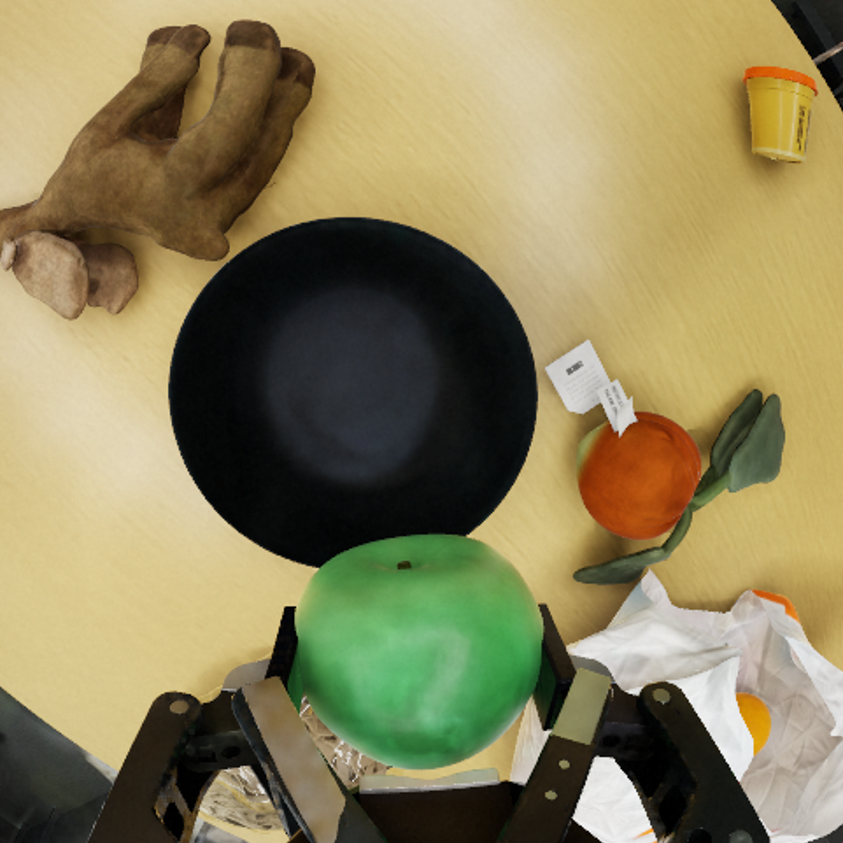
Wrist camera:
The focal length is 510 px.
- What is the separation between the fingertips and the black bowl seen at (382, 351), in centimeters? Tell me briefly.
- Estimated at 16 centimeters.
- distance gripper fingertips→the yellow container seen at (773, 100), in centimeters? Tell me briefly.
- 35 centimeters in a straight line.
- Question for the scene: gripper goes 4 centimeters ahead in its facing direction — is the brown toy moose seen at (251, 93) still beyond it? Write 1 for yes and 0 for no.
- 1
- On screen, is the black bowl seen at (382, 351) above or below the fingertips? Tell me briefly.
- In the frame, the black bowl seen at (382, 351) is above the fingertips.
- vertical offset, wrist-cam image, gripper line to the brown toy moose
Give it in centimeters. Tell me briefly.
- 20 centimeters up relative to the gripper axis.
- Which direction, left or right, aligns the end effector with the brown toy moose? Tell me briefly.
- Pretty sure it's left.
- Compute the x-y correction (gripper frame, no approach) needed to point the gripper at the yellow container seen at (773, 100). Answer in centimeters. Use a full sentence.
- It's 22 centimeters right and 25 centimeters up in the gripper's frame.
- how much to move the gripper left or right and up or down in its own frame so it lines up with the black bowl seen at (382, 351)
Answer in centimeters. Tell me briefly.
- The gripper should go 1 centimeter left and 7 centimeters up.
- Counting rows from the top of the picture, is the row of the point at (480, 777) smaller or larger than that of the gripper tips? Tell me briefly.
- The row number is larger for the point at (480, 777).
